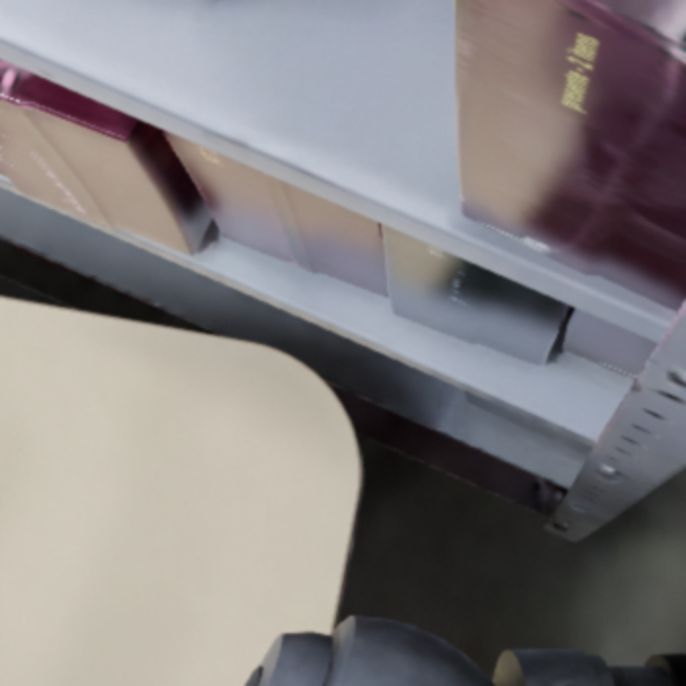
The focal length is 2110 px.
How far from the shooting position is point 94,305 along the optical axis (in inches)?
62.59

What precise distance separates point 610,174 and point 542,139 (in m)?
0.01

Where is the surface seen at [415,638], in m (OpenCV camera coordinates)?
(0.025, 0.102, 0.732)

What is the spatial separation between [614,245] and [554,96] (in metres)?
0.11

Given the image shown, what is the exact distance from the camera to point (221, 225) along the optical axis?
0.83 meters

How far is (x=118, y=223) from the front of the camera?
2.795 ft

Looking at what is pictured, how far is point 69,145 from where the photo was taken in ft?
2.34

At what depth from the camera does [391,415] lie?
156.3 centimetres

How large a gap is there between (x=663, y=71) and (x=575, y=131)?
0.189ft

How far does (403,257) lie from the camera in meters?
0.69

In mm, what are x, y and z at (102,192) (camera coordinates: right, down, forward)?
(-91, -57, 793)

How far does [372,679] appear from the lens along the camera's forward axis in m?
0.71

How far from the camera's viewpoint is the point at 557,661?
2.436 feet

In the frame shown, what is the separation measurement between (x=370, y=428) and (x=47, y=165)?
813 millimetres

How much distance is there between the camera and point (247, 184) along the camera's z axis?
70.6 centimetres

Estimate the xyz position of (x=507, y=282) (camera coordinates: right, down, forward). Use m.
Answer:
(0.052, -0.019, 0.667)
